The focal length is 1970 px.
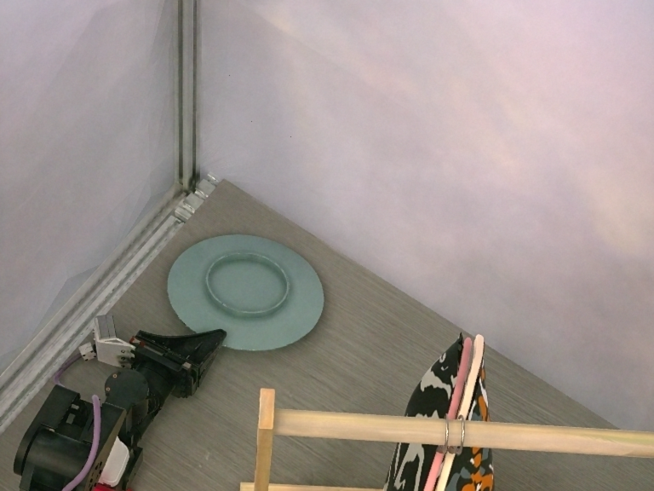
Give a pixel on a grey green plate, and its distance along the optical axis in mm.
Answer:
(243,299), 2738 mm

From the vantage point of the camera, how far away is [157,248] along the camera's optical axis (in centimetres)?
284.1

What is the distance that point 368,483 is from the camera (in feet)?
8.732

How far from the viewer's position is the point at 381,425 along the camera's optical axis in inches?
82.07

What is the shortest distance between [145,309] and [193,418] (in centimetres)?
18.2

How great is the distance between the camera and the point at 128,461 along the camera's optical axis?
2546mm

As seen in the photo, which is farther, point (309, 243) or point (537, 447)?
point (309, 243)

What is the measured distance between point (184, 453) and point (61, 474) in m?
0.391

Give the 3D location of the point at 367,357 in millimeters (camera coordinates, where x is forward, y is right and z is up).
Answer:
(2757, 57, -157)

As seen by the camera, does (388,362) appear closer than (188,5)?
No

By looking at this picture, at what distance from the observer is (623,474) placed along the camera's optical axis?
105.94 inches

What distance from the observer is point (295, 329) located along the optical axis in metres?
2.721

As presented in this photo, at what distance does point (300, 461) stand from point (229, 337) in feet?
0.634

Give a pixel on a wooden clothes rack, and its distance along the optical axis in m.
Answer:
(434, 426), 2.087 m

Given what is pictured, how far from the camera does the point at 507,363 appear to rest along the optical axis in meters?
2.766

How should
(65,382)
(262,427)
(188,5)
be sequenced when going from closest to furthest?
(262,427)
(188,5)
(65,382)

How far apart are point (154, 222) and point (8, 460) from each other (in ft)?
1.465

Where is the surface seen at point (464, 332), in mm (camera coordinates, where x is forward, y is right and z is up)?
(2787, 194, -122)

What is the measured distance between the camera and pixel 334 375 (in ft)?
8.990
